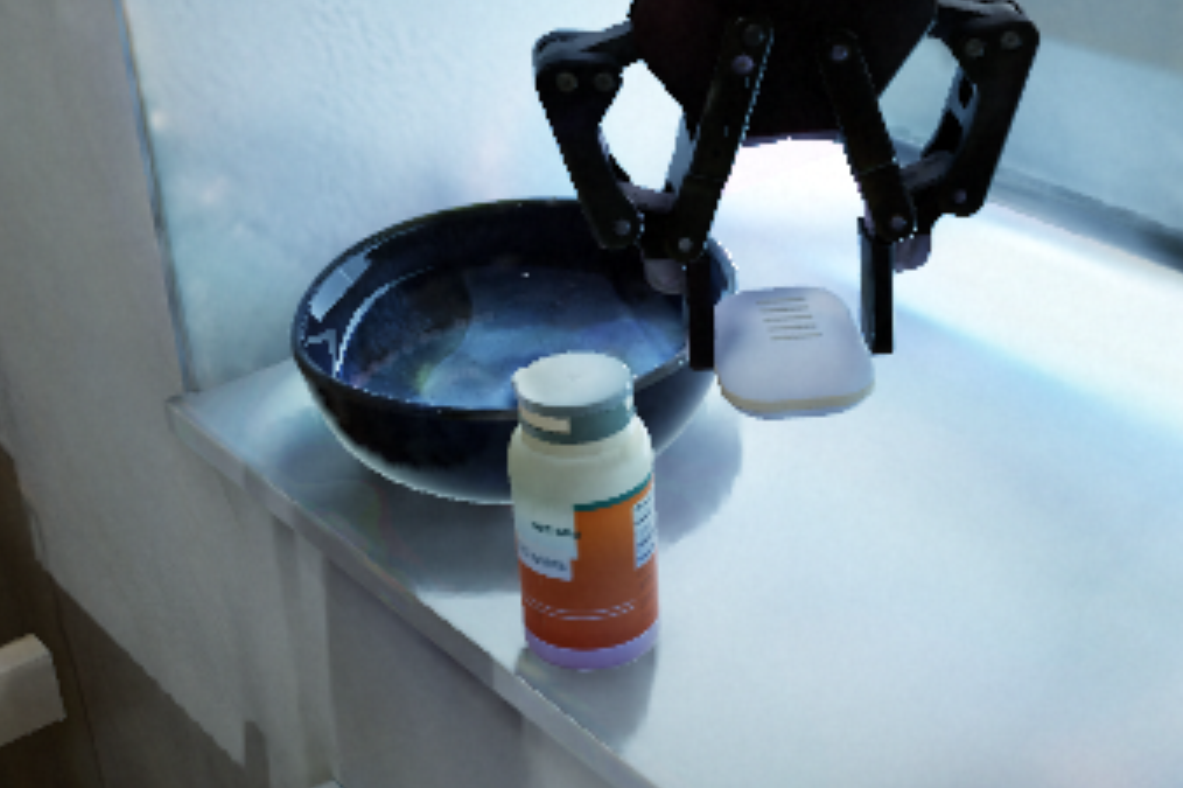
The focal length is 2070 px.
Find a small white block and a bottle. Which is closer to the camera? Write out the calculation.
Small white block: at (799, 344), depth ~ 59.8 cm
Bottle: at (568, 404), depth ~ 68.2 cm
Comparison: 59.8 < 68.2
Closer to the camera: small white block
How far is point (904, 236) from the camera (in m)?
0.59
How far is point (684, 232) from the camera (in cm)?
58.4
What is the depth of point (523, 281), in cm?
93.9
